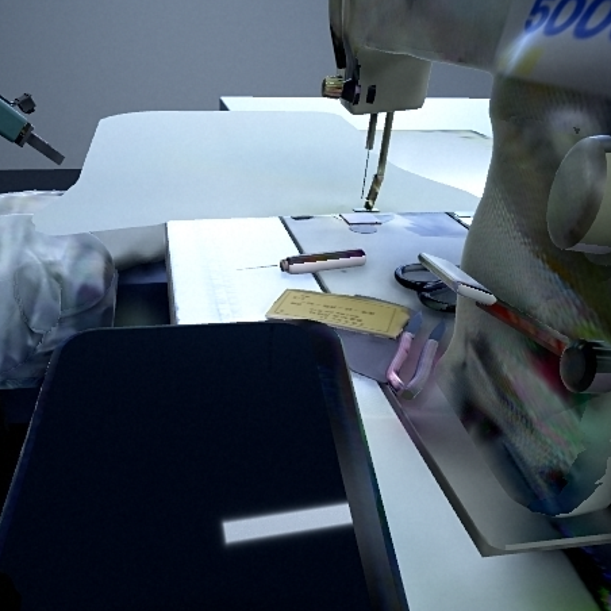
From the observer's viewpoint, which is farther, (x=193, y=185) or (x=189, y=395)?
(x=193, y=185)

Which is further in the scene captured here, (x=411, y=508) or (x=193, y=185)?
(x=193, y=185)

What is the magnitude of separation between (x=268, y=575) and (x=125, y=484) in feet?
0.104

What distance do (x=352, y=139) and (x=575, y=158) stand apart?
0.726 m

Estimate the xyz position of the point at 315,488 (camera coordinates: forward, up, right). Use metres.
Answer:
(0.106, -0.034, 0.002)

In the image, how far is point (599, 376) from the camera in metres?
0.223

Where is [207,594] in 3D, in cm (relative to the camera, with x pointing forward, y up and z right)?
(8.7, -4.5, -1.5)

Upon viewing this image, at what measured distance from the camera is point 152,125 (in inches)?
37.98

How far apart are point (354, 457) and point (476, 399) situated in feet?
0.683

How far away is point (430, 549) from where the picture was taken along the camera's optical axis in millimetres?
229

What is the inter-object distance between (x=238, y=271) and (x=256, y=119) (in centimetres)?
64.5

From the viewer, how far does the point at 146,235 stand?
1.368 m

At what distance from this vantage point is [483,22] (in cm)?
32.5

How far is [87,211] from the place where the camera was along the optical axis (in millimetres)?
597

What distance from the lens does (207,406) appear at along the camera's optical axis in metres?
0.121

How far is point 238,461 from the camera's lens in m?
0.110

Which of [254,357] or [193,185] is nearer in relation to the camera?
[254,357]
